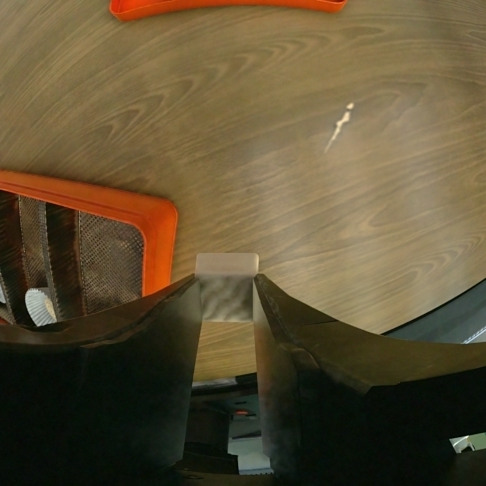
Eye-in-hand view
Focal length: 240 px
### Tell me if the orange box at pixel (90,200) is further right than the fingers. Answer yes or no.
no

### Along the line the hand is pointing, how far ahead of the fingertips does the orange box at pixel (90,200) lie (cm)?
around 6.3 cm

